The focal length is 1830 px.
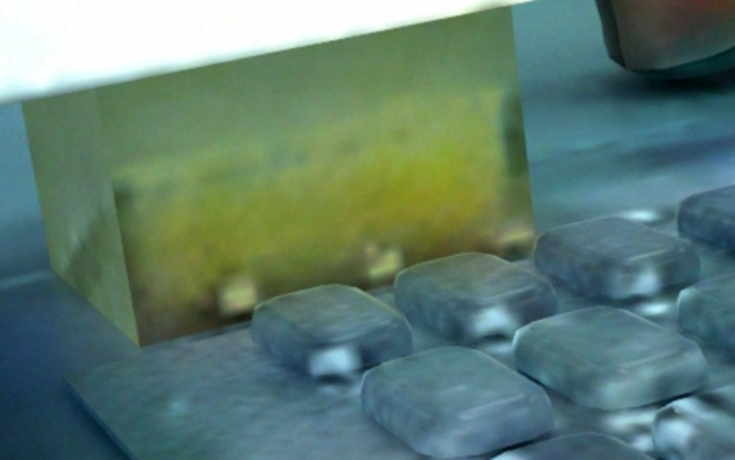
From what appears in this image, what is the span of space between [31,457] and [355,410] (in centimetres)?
6.5

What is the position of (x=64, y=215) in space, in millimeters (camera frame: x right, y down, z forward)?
(-77, -4, 465)

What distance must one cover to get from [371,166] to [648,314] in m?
0.08

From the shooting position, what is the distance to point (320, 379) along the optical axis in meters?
0.37

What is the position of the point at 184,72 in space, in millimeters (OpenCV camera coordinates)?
(-41, -35, 411)

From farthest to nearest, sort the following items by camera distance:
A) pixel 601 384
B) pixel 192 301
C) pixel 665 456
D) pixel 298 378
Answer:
pixel 192 301 > pixel 298 378 > pixel 601 384 > pixel 665 456

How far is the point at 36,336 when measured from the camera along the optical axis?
0.44 meters

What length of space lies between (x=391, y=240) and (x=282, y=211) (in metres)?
0.03

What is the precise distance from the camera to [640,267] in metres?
0.40

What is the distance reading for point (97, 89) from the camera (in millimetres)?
404

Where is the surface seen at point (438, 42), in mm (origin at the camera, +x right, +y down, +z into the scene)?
(17, -44, 434)

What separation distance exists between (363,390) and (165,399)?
48 millimetres

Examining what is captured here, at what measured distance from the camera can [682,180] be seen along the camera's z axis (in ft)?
1.64

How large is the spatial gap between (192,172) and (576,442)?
144 millimetres

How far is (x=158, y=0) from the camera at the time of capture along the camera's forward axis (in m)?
0.33

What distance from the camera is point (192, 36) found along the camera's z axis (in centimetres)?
32.8

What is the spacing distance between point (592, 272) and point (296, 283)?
73 mm

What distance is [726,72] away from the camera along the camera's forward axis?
2.068 ft

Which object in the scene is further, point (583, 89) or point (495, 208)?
point (583, 89)

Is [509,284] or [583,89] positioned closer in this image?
[509,284]

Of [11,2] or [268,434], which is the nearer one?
[11,2]

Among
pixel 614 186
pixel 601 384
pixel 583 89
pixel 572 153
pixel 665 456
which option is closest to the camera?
pixel 665 456

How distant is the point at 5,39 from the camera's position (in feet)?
1.03
